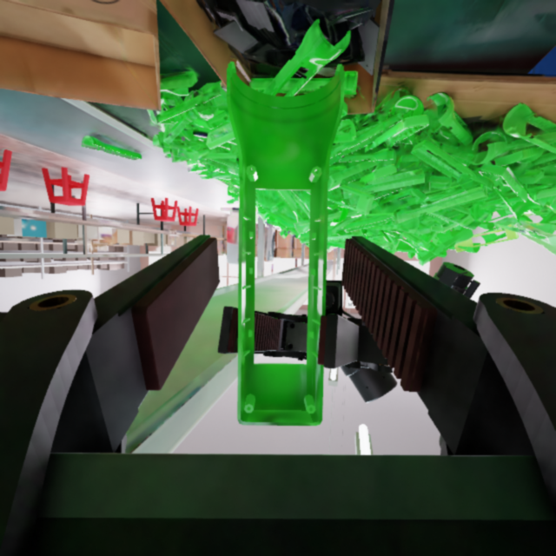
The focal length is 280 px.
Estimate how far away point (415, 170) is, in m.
0.582
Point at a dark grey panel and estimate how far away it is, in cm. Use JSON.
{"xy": [239, 40], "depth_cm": 36.1}
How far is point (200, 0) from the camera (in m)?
0.307
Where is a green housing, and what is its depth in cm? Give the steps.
Location: (291, 129)
Edge pixels: (285, 96), (285, 425)
Span in pixels = 425 - 96 = 329 px
Real span ≈ 17.2 cm
Depth = focal length × real span / span in pixels = 280 × 17.2 / 329 = 14.6 cm
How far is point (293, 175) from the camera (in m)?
0.141
